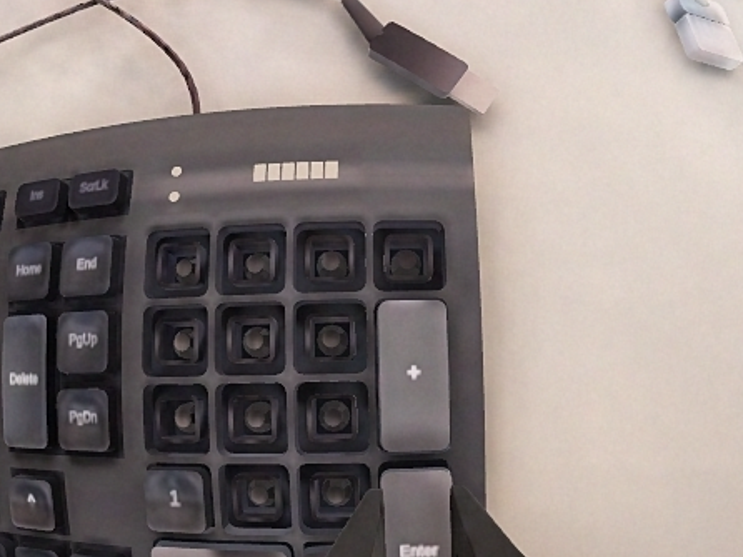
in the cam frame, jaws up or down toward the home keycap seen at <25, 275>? Up.
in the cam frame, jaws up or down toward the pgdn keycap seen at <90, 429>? Up.
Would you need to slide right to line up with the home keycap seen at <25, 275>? No.
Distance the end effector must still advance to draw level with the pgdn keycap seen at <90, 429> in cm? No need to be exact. 1 centimeter.
